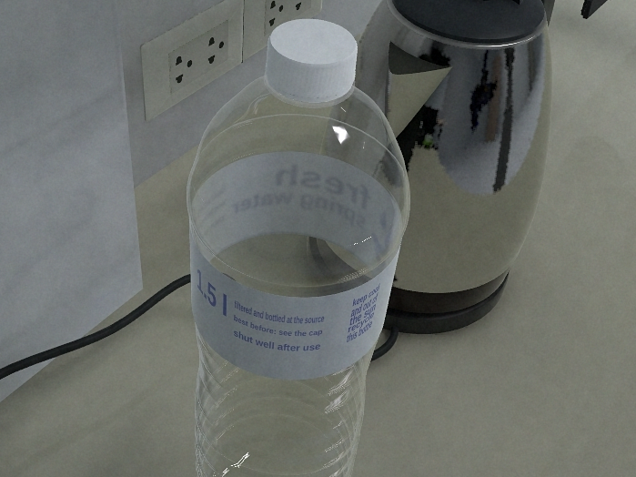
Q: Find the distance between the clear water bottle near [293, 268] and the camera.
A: It's about 30 cm away.
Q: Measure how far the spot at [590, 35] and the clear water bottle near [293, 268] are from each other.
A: Estimated: 76 cm.
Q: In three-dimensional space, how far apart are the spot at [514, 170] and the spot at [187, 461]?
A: It comes to 27 cm.
